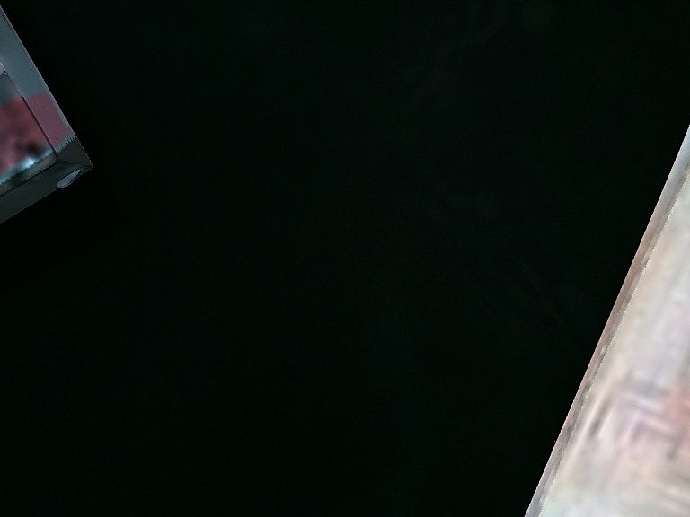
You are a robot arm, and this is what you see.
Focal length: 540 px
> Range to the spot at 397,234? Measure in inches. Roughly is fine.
5 inches.
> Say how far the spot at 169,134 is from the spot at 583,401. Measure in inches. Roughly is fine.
5 inches.
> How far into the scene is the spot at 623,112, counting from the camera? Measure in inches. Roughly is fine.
5 inches.
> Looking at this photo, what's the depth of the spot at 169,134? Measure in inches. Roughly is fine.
5 inches.
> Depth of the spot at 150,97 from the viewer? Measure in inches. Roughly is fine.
5 inches.
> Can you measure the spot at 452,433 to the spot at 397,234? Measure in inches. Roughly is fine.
2 inches.
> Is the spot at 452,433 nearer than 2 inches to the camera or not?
No.
